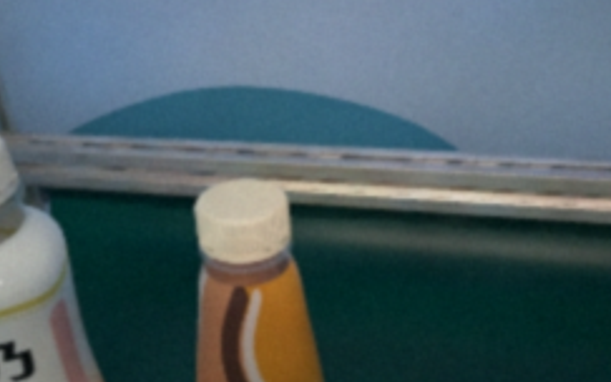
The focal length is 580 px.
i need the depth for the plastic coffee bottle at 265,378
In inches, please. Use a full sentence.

The distance from the camera to the plastic coffee bottle at 265,378 is 7.6 inches.

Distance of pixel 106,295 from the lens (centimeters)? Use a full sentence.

Pixel 106,295 sits 39.8 centimeters from the camera.

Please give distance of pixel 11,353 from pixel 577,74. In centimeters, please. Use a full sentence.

The distance separating pixel 11,353 and pixel 577,74 is roughly 35.1 centimeters.

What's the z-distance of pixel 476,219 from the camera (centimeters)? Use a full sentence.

Seen from the camera, pixel 476,219 lies at a depth of 40.6 centimeters.

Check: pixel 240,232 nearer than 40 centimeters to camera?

Yes.

